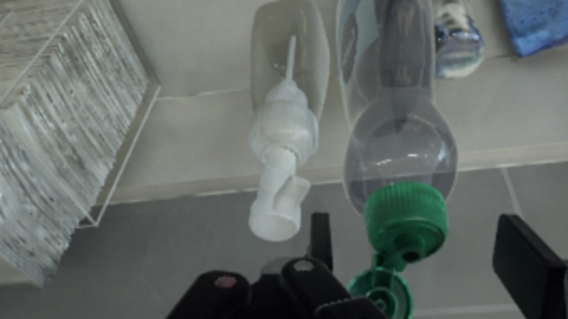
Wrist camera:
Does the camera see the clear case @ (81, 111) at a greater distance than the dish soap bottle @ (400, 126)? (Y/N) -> Y
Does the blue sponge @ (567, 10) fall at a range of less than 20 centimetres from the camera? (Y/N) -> N
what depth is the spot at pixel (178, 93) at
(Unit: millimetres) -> The depth is 417 millimetres.
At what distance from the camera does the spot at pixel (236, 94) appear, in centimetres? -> Roughly 40.4 centimetres from the viewpoint.
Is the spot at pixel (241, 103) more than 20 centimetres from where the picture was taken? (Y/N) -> Y
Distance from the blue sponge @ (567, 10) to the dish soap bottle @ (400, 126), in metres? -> My estimate is 0.224 metres.
